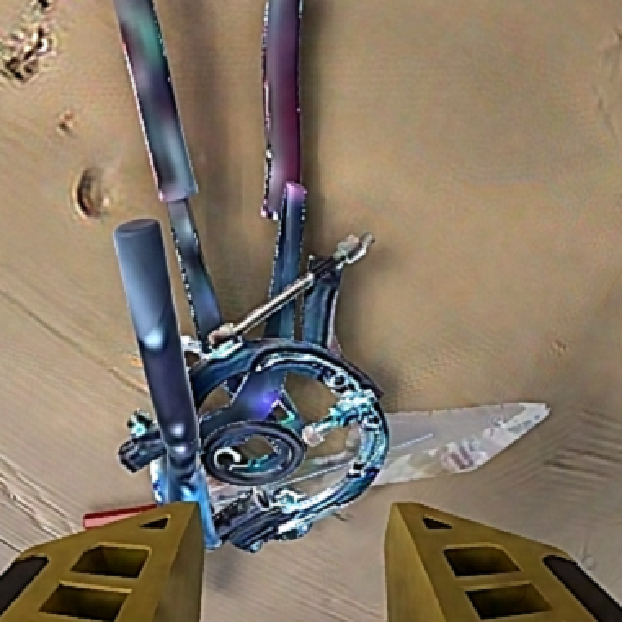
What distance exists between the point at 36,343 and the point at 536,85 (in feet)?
0.838

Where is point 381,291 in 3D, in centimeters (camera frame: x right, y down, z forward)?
(3.0, -0.9, 21.1)

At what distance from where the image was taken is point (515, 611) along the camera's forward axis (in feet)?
0.195

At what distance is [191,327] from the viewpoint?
21.2cm

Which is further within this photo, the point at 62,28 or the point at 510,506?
the point at 510,506

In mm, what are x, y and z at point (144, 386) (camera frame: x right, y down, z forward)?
(-79, 35, 221)

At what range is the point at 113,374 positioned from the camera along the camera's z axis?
218 mm

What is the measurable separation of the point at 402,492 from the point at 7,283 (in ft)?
0.763

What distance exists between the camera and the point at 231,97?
0.583 ft

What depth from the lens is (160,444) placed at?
7.88 inches

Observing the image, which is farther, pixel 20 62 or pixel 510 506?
pixel 510 506

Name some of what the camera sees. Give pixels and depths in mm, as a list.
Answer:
- pliers [183,226]: 176 mm
- dark blue rod [146,275]: 149 mm
- black ring [209,462]: 205 mm

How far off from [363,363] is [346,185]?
8.1 centimetres

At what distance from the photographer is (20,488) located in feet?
0.792

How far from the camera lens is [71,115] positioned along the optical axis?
0.569 feet

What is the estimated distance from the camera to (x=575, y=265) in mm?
211

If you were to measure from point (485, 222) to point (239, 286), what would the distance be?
110 mm

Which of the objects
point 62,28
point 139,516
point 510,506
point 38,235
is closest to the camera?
point 139,516
